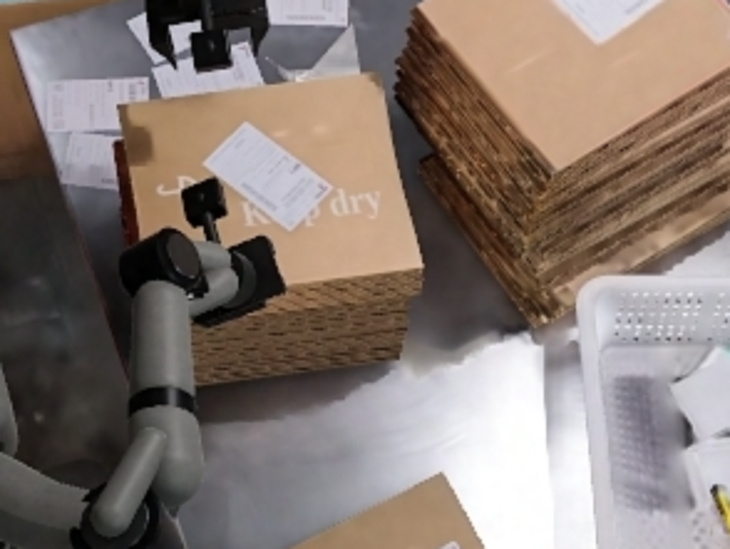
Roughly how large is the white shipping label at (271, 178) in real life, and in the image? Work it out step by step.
Real size ~ 12.7 cm
Opposite edges: (223, 142), (310, 208)
Apparent size = sqrt((310 - 223)**2 + (208 - 142)**2) = 109 px
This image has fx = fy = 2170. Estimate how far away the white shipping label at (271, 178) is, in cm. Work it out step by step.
Depth = focal length * real size / apparent size = 2170 * 12.7 / 109 = 252.8 cm
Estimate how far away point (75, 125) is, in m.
2.764
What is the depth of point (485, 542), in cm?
248.7
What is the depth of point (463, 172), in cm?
249.4
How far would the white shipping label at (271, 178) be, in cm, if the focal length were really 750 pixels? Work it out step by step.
Depth = focal length * real size / apparent size = 750 * 12.7 / 109 = 87.4 cm
